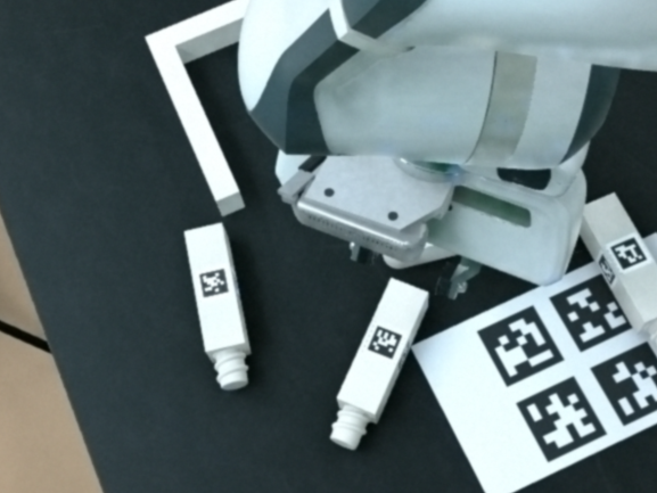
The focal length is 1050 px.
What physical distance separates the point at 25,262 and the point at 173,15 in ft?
0.840

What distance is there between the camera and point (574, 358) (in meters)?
0.777

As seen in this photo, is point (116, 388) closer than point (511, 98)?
No

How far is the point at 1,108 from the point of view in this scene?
2.954ft

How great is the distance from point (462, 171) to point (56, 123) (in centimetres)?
41.9

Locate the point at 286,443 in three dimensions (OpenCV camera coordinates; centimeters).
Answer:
(-3.1, 14.5, 77.0)

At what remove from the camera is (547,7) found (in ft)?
0.972

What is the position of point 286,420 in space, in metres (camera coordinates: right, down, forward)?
(-0.031, 0.129, 0.776)

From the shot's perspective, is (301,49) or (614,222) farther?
(614,222)

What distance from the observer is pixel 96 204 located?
858mm

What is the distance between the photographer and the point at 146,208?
85.2 centimetres

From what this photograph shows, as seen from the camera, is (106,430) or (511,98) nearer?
(511,98)

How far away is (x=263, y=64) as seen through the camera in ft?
1.546

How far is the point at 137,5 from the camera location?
3.054ft

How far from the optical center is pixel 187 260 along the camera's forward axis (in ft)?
2.730

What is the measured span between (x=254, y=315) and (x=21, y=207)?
0.726 ft

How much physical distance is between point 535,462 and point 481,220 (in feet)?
0.666

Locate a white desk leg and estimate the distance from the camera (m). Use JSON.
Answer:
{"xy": [348, 428], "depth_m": 0.744}
